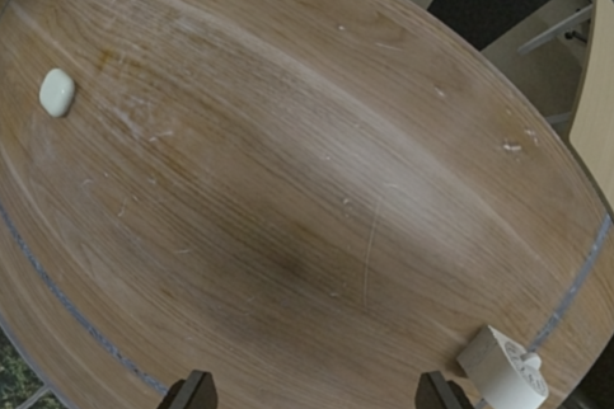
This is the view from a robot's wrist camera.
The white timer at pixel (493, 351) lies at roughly 17.5 cm from the camera.
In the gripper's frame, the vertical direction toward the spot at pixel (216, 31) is up.
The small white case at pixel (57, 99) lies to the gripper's left.
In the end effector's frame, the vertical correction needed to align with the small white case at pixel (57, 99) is 16.9 cm up.
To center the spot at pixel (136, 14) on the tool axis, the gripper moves 18.0 cm left and 25.0 cm up.
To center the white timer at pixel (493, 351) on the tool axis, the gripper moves 15.2 cm right and 6.2 cm down.
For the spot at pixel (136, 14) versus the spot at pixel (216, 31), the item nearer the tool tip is the spot at pixel (216, 31).
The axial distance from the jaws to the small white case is 9.2 cm.
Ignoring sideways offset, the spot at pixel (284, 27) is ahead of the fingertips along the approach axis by 11.0 cm.
